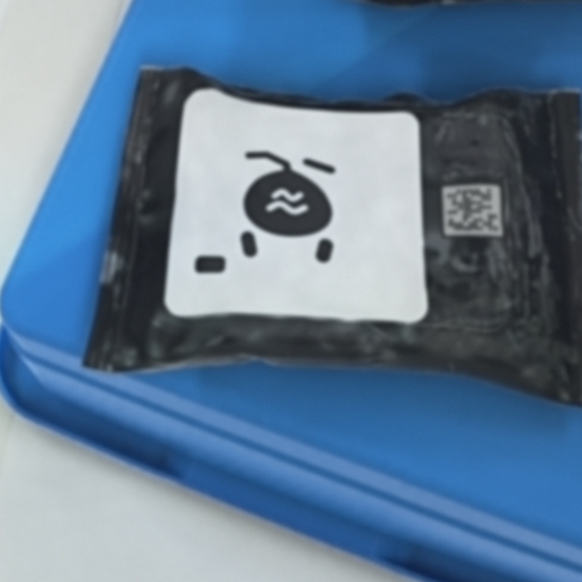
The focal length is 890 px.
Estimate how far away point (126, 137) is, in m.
0.245
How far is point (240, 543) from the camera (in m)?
0.306
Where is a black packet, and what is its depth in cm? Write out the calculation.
Pixel: (458, 201)
Endpoints: (345, 368), (365, 100)
Size in the image = √((365 - 345)² + (368 - 100)²) = 269 px
Physical size ≈ 7.1 cm
Distance = focal length · physical size / size in the image = 890 · 7.1 / 269 = 23.5 cm
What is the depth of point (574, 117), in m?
0.243
